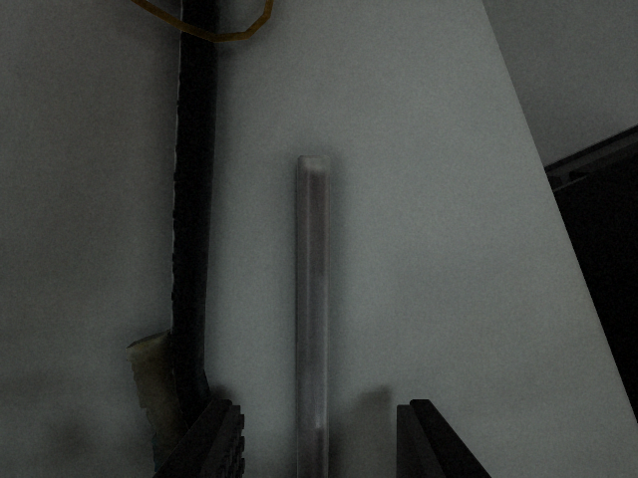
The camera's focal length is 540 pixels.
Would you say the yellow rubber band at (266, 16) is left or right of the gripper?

left

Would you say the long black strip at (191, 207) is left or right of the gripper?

left

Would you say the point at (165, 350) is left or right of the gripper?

left

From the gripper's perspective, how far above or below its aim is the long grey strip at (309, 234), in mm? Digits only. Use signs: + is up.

+46

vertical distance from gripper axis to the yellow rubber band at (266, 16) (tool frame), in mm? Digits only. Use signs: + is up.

+99

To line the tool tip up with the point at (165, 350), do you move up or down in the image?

up

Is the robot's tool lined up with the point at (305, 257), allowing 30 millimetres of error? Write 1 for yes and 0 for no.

0

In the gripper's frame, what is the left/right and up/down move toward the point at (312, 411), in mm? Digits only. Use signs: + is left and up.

(+2, +1)

